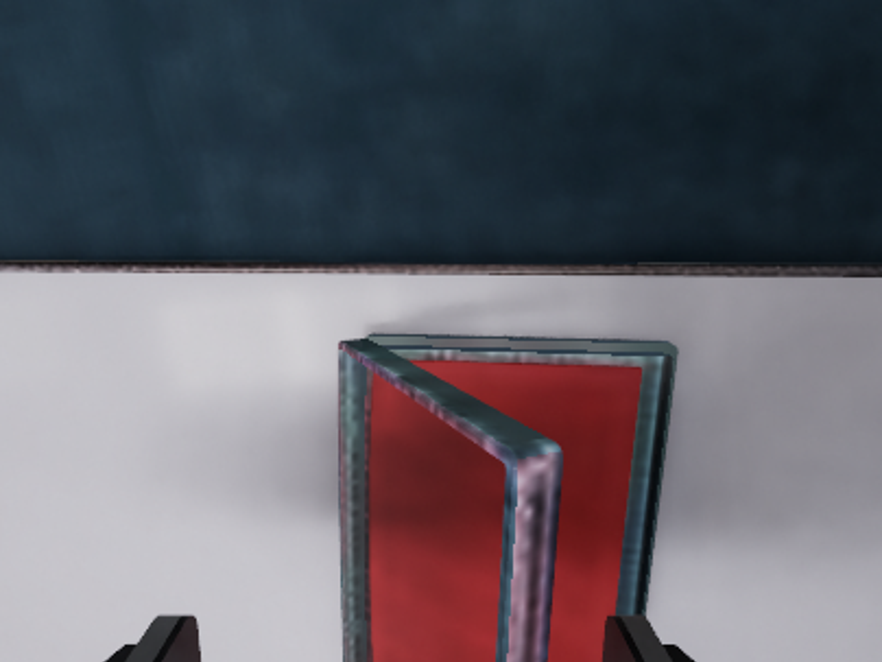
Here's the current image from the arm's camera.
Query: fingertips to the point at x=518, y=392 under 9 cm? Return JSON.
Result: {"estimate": true}
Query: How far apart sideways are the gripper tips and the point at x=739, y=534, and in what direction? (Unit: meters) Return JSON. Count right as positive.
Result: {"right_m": 0.093}
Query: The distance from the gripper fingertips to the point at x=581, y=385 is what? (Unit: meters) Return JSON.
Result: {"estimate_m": 0.072}
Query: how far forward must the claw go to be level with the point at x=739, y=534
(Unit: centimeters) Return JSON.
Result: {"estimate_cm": 3.2}
